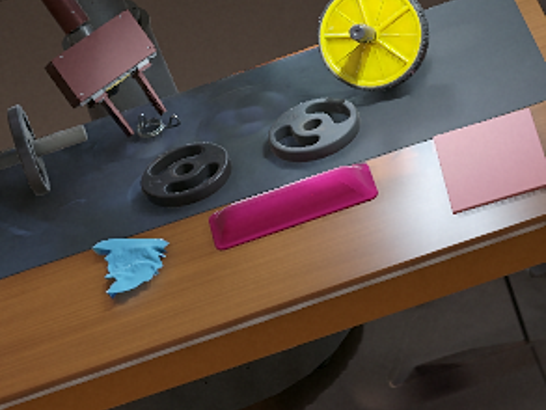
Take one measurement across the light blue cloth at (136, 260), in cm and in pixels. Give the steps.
Real span ~ 9.1 cm
Opposite edges: (108, 270), (165, 250)
Span in pixels = sqrt((165 - 108)**2 + (270 - 250)**2) = 60 px
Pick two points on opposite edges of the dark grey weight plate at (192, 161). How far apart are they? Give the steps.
Real span ~ 14.6 cm
Opposite edges: (141, 190), (231, 160)
Span in pixels = sqrt((231 - 141)**2 + (190 - 160)**2) = 95 px
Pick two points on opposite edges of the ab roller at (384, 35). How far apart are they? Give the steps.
Real span ~ 17.4 cm
Opposite edges: (317, 35), (428, 35)
Span in pixels = 428 - 317 = 111 px
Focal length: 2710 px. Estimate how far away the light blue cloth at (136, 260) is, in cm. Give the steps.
Distance = focal length * real span / span in pixels = 2710 * 9.1 / 60 = 411.0 cm
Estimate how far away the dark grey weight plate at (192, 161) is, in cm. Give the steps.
Distance = focal length * real span / span in pixels = 2710 * 14.6 / 95 = 416.5 cm
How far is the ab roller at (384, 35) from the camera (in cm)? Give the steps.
Distance = focal length * real span / span in pixels = 2710 * 17.4 / 111 = 424.8 cm
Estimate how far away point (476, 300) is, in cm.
497.5
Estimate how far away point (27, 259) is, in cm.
419.4
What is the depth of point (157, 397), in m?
4.87
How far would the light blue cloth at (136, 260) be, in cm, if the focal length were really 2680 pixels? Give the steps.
Distance = focal length * real span / span in pixels = 2680 * 9.1 / 60 = 406.5 cm
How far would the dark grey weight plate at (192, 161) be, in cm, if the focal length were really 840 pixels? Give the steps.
Distance = focal length * real span / span in pixels = 840 * 14.6 / 95 = 129.1 cm
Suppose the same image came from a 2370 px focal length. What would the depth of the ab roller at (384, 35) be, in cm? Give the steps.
Distance = focal length * real span / span in pixels = 2370 * 17.4 / 111 = 371.5 cm
